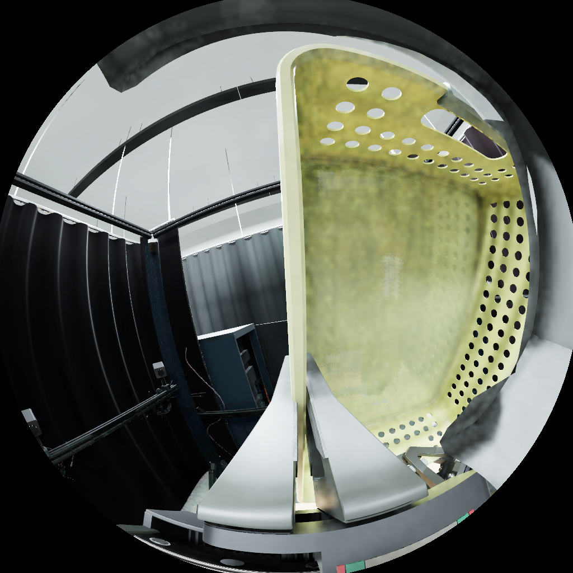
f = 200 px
* **lens-to-spot at (409, 308) distance:** 5.7 inches
* **the light green plastic basket at (392, 346) distance to camera:** 6.1 inches
* **the spot at (409, 308) ↔ the light green plastic basket at (392, 346) distance:** 1.4 inches
